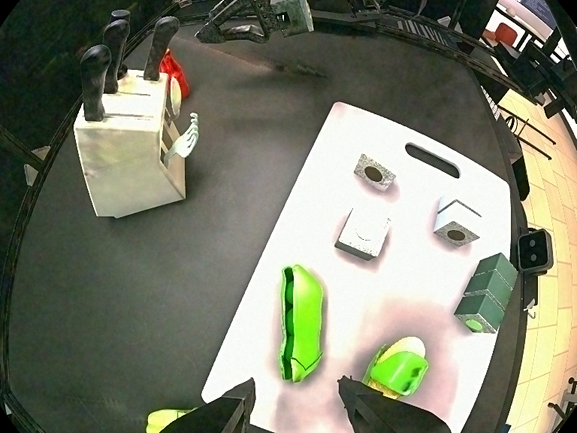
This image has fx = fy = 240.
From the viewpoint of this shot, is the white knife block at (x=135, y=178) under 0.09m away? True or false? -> False.
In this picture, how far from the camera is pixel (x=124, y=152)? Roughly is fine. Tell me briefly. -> Pixel (x=124, y=152) sits 0.14m from the camera.
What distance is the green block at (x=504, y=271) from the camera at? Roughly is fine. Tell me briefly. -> Looking through the camera, the green block at (x=504, y=271) is about 0.15m away.
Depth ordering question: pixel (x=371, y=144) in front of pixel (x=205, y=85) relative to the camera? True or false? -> True.
